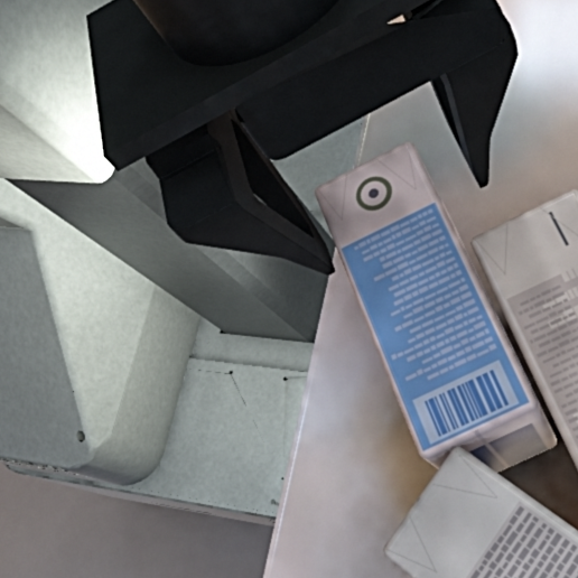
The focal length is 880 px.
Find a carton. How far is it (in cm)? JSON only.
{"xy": [441, 383], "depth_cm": 27.2}
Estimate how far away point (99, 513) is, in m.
1.228
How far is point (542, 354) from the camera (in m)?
0.267
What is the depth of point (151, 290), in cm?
91.0
